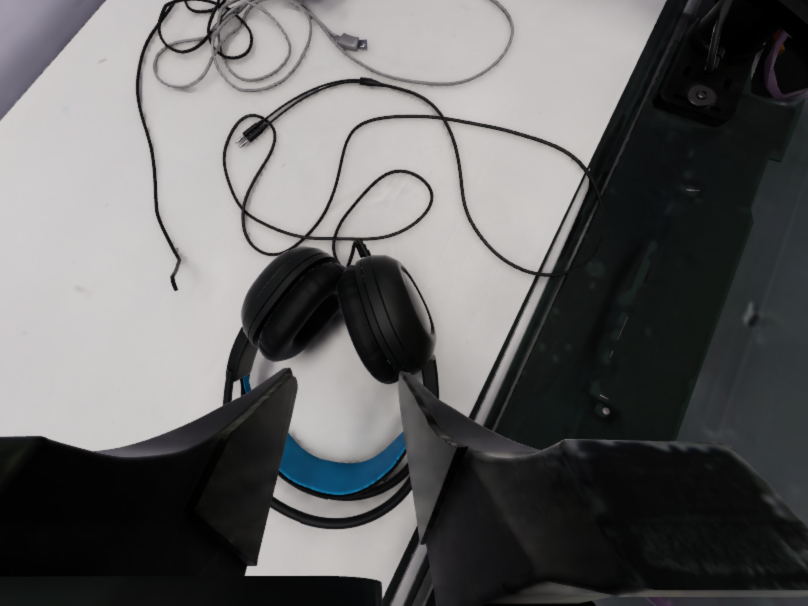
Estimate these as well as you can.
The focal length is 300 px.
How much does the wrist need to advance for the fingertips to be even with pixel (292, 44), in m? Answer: 0.426m
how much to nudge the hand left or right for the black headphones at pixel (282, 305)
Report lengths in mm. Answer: left 52mm
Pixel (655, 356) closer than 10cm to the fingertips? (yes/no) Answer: no
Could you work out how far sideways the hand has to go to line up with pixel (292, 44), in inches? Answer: left 3.4in
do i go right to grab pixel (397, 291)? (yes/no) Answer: yes
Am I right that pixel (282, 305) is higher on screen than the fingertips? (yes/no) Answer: yes
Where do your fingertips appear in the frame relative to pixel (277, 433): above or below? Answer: above
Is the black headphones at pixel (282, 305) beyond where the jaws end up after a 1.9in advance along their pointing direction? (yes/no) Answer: yes
